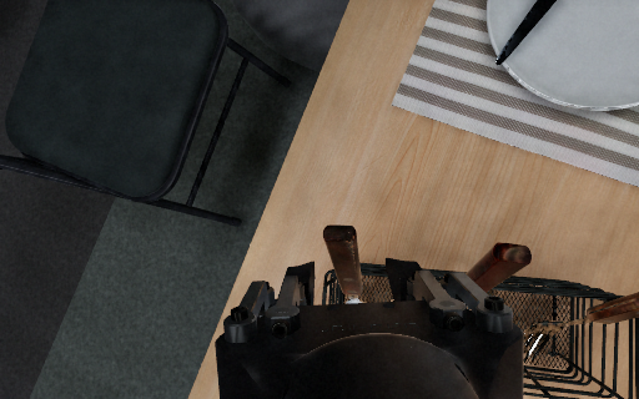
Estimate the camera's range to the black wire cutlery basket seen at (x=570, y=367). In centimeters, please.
about 33.1 centimetres

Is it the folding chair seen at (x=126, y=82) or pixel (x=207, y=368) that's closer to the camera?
pixel (x=207, y=368)

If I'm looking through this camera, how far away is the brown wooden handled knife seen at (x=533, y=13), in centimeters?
about 37.2 centimetres

